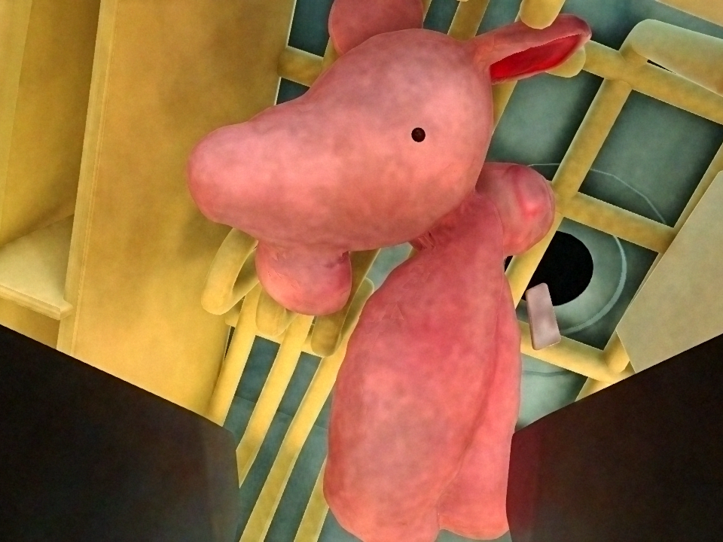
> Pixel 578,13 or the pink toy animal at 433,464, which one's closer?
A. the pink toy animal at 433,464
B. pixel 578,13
A
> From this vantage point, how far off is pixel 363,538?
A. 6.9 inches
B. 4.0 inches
B
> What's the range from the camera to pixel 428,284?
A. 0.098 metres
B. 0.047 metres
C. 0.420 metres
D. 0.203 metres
A
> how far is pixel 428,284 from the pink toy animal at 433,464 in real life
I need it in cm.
2.2 centimetres
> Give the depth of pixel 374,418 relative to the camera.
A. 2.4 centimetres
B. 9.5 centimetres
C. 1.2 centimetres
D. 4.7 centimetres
B
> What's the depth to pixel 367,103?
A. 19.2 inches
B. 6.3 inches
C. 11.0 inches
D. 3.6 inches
D
